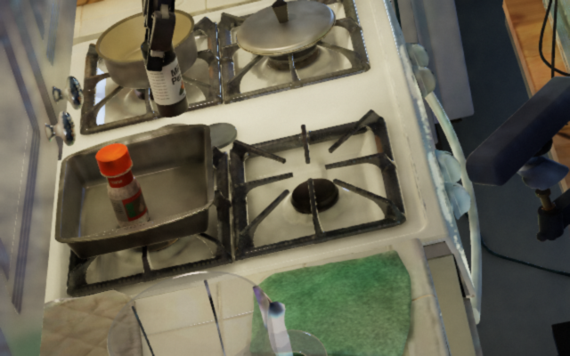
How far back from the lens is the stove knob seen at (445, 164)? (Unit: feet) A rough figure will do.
7
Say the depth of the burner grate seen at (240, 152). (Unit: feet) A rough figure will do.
7
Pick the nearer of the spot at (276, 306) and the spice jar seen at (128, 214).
spot at (276, 306)
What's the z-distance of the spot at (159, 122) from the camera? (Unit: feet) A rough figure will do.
8
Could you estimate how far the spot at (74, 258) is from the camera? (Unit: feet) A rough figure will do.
7
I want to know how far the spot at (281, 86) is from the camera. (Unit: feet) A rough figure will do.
8
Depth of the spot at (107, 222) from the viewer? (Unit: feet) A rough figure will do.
7
